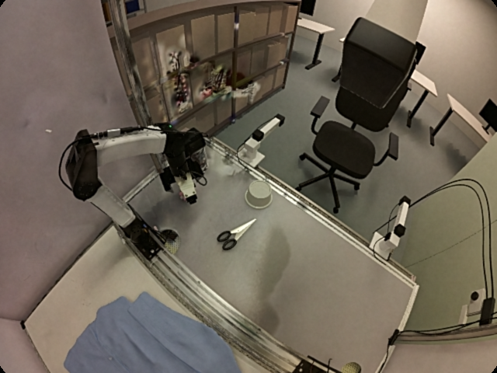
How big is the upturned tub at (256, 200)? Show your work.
Physical size ≈ 10.7 cm
Edge pixels: (258, 180), (258, 209)
Size in the image = 209 − 180 = 29 px
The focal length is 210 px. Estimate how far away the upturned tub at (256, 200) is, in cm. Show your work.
Distance from the camera = focal length × physical size ÷ size in the image = 210 × 10.7 ÷ 29 = 77.5 cm
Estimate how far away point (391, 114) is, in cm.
124.1
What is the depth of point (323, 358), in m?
0.494
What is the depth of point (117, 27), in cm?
34.1
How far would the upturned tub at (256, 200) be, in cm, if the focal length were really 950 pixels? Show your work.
Distance from the camera = focal length × physical size ÷ size in the image = 950 × 10.7 ÷ 29 = 350.5 cm
